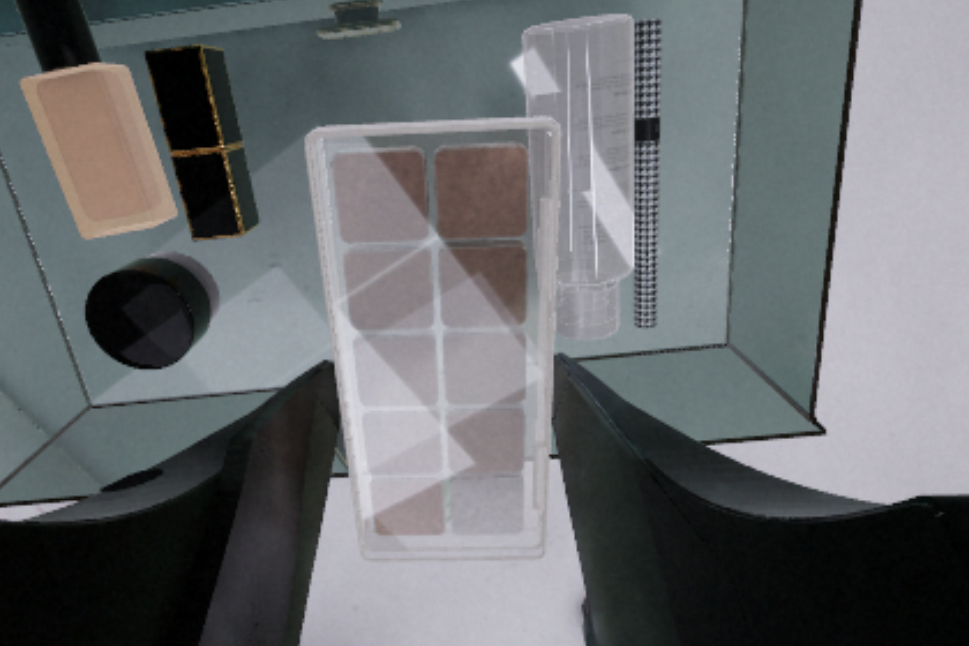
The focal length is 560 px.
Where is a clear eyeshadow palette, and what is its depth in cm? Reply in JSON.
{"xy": [441, 379], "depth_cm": 14.1}
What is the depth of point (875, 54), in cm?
30.7
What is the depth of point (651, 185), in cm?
23.5
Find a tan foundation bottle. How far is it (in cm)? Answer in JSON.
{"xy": [107, 171], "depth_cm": 22.4}
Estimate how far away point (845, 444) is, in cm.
38.8
